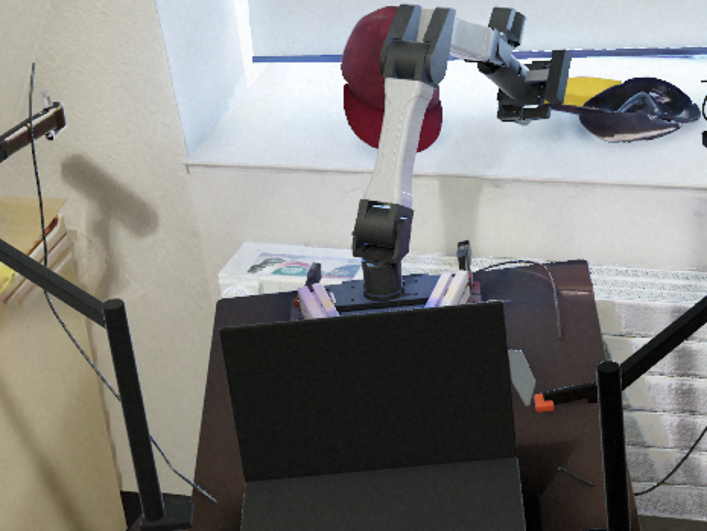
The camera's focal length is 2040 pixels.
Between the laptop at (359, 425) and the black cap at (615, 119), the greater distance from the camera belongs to the black cap.
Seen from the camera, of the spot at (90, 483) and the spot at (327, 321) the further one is the spot at (90, 483).
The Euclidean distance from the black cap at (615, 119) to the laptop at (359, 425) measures 1.14 meters.
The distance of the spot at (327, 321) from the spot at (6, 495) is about 1.25 meters.
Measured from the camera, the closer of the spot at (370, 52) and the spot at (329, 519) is the spot at (329, 519).
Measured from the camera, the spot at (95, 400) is 3.93 meters away.
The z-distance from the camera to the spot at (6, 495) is 3.63 meters.
